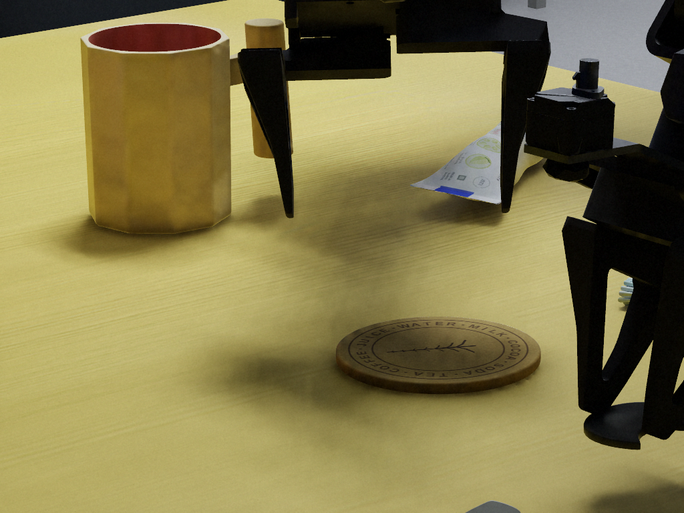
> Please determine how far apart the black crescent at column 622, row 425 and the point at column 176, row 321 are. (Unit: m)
0.30 metres.
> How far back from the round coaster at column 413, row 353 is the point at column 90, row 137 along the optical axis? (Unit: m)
0.22 metres.
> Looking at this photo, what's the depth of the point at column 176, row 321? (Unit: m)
1.26 metres.
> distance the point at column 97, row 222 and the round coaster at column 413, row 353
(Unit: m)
0.29 metres.
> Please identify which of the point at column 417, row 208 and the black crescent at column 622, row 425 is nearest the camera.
The black crescent at column 622, row 425.
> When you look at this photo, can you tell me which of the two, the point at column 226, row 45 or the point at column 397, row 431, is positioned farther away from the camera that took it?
The point at column 226, row 45.
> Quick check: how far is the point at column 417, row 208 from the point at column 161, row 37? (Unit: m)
0.18 metres.
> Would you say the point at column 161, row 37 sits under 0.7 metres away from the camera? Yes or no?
No.
